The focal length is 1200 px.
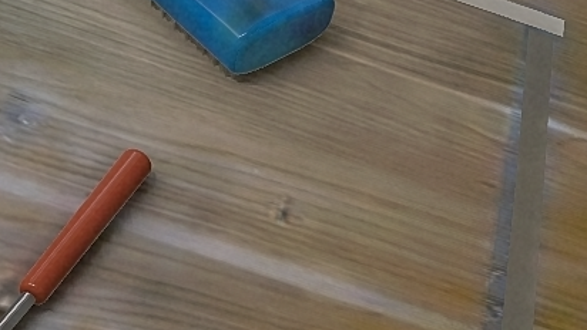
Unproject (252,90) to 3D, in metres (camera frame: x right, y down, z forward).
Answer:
(-0.023, -0.042, 0.680)

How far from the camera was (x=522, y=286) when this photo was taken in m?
0.633

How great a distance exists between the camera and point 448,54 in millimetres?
740

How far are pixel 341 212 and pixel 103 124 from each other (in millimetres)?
133

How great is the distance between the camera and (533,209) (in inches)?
26.45

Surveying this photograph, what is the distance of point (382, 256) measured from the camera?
2.045 ft

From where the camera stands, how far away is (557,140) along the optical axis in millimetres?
714

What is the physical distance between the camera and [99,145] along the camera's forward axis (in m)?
0.627

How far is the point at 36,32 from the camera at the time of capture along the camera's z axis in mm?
669

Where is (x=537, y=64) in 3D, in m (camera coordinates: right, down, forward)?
(0.153, -0.063, 0.755)

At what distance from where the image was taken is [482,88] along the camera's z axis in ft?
2.388

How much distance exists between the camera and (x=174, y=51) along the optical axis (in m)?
0.685

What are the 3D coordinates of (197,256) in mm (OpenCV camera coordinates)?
(-48, 46, 595)
